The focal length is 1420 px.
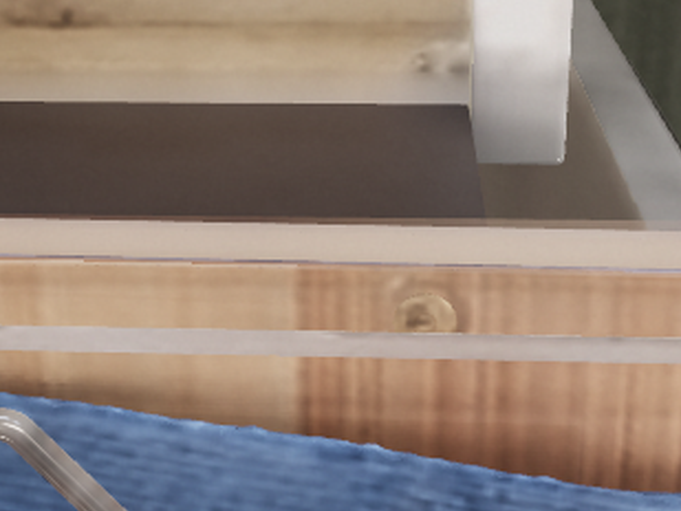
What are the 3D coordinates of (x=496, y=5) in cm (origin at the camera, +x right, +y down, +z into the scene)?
(2.5, -3.9, 22.4)

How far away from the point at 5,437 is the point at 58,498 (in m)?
0.038

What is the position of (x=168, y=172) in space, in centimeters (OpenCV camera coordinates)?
(-2.4, -1.2, 19.9)

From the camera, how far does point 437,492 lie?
0.529ft

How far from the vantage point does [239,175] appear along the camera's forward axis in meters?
0.198

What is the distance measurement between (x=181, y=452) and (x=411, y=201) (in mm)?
48

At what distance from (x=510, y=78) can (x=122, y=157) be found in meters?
0.065

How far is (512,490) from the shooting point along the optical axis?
161mm

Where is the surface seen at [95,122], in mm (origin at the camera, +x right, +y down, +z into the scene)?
(-39, -21, 223)

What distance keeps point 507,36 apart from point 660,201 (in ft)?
0.117

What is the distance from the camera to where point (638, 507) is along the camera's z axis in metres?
0.161

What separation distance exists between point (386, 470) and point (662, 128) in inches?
4.41

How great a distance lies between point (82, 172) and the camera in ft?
0.654

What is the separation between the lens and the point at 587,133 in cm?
26.8

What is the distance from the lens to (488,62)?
0.228 m

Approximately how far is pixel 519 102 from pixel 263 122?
42mm

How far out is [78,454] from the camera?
0.162 m

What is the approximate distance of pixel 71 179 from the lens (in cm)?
19.7

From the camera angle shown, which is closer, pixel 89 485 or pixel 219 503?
pixel 89 485
